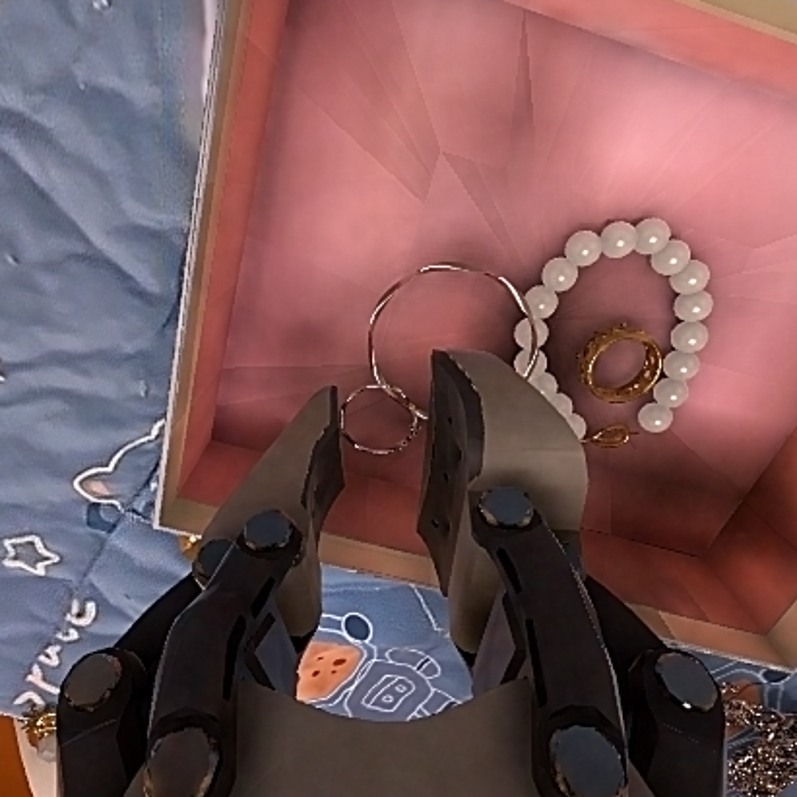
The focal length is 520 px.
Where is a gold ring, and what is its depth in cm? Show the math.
Pixel: (605, 340)
Opposite edges: (590, 339), (650, 389)
Span in pixels = sqrt((650 - 590)**2 + (389 - 339)**2) = 78 px
Real span ~ 2.5 cm
Distance = focal length * real span / span in pixels = 520 * 2.5 / 78 = 16.7 cm
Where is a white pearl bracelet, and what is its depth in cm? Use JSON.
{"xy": [677, 258], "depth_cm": 14.6}
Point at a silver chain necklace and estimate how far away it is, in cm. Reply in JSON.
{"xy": [784, 778], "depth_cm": 25.8}
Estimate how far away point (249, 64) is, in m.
0.11
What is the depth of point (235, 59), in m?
0.11
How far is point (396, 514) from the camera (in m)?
0.17
